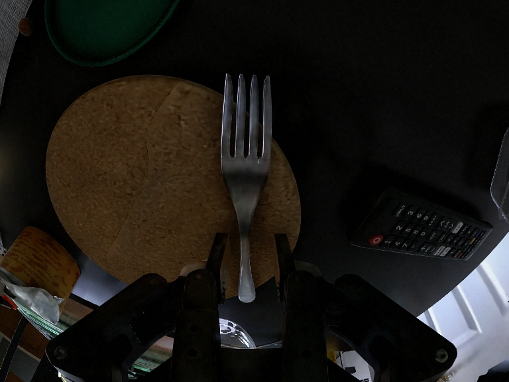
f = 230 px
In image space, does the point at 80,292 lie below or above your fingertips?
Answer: Below
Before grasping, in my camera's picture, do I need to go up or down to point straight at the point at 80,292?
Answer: Down
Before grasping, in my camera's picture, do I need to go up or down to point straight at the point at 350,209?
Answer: Up
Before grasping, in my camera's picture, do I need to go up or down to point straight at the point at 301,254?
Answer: Down
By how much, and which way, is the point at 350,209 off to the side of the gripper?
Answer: Right by 6.4cm
